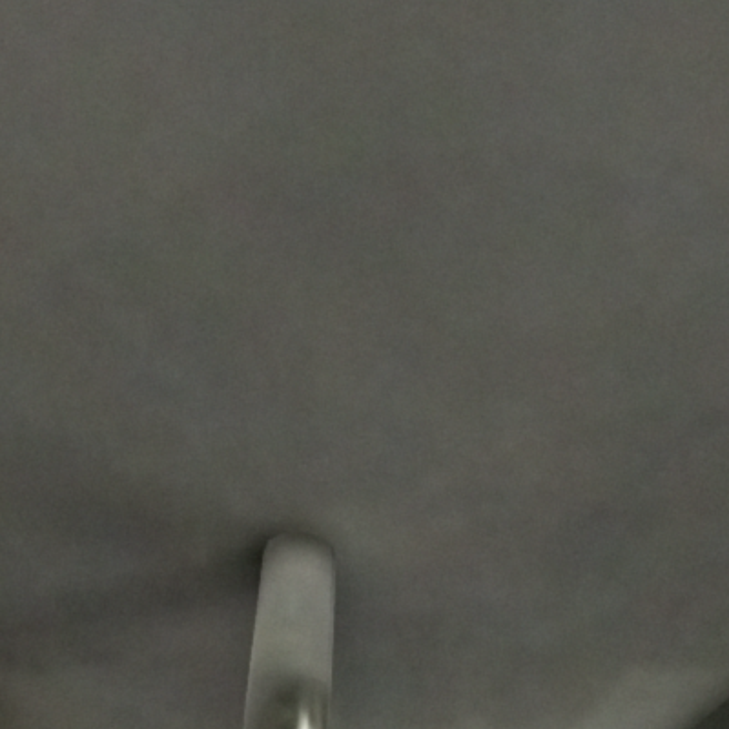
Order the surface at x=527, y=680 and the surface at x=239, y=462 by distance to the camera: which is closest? surface at x=239, y=462
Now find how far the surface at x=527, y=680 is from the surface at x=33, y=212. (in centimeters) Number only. 9
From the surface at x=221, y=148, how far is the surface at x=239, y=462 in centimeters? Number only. 3
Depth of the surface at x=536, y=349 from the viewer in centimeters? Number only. 5
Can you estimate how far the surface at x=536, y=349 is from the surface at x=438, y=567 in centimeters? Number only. 3
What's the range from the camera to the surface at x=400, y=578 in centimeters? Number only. 7
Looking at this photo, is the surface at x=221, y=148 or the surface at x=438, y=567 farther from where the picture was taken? surface at x=438, y=567
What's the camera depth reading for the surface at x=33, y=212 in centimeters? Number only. 4
